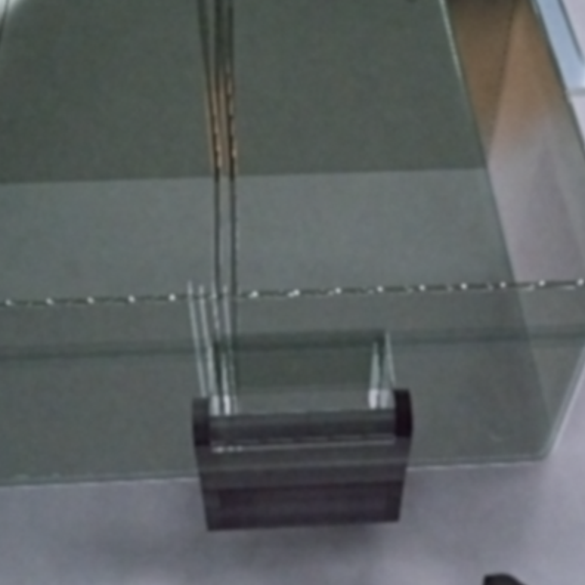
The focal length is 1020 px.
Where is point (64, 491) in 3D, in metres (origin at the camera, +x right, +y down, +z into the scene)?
(-0.033, 0.028, 0.146)

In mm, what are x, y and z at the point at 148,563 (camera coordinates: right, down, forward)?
(-20, 37, 139)

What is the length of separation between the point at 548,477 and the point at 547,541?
10mm

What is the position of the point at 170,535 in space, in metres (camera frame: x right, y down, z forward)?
(-0.017, 0.034, 0.142)

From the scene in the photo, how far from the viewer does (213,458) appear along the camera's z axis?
0.396 feet

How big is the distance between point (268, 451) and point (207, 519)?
0.061 feet

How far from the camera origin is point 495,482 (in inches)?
5.76

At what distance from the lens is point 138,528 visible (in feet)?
0.467

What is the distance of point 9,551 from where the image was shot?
14.0 cm

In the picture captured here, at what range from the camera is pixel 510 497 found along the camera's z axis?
0.145 m

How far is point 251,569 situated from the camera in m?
0.138

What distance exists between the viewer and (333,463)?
12.3 centimetres

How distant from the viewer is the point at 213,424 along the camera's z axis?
0.118 metres

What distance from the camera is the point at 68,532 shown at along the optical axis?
0.142 metres
